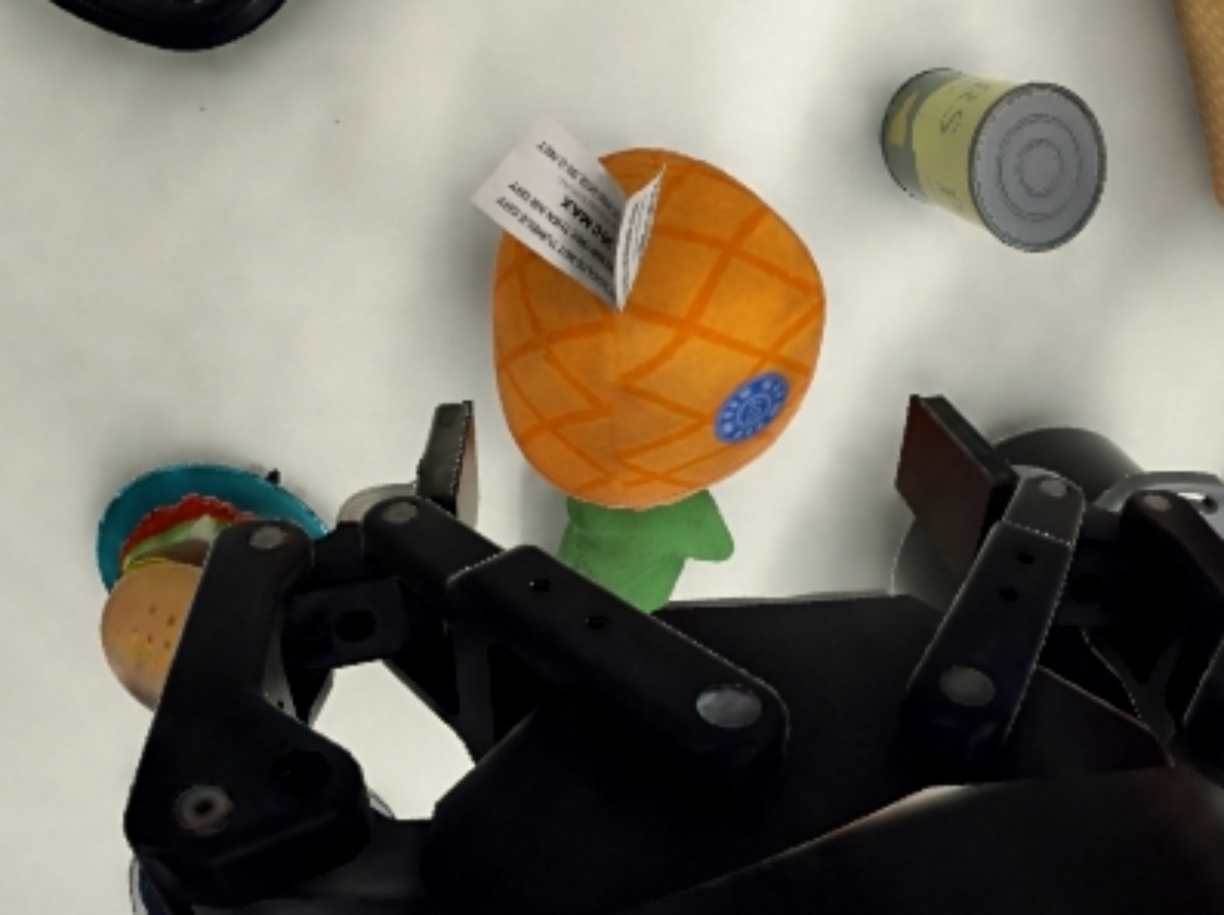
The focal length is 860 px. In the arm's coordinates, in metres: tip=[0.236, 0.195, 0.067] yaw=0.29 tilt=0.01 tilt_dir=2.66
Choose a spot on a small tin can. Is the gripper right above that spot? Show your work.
Small tin can: pixel (966, 134)
Where the gripper would land: (681, 401)
Error right in the picture ≈ 0.078 m
Error up in the picture ≈ 0.057 m
Picture right, in the arm's axes = (cos(yaw), sin(yaw)) = (cos(0.29), sin(0.29)) = (0.958, 0.286)
Picture up, in the arm's axes = (-sin(yaw), cos(yaw)) = (-0.286, 0.958)
Move = error right × picture right + error up × picture up = 0.078 × (0.958, 0.286) + 0.057 × (-0.286, 0.958) = (0.058, 0.077) m
New position = tip + move = (0.236, 0.195) + (0.058, 0.077) = (0.294, 0.272) m
Distance to move = √(0.058² + 0.077²) = 0.096 m
Lined up (within 0.02 m)? 0.096 ≥ 0.02, so no
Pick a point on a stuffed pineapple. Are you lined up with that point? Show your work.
Stuffed pineapple: pixel (618, 352)
Where the gripper would land: (681, 401)
Error right in the picture ≈ -0.014 m
Error up in the picture ≈ 0.012 m
Picture right, in the arm's axes = (cos(yaw), sin(yaw)) = (cos(0.29), sin(0.29)) = (0.958, 0.286)
Picture up, in the arm's axes = (-sin(yaw), cos(yaw)) = (-0.286, 0.958)
Move = error right × picture right + error up × picture up = -0.014 × (0.958, 0.286) + 0.012 × (-0.286, 0.958) = (-0.017, 0.007) m
New position = tip + move = (0.236, 0.195) + (-0.017, 0.007) = (0.219, 0.202) m
Distance to move = √((-0.017)² + 0.007²) = 0.018 m
Lined up (within 0.02 m)? 0.018 < 0.02, so yes
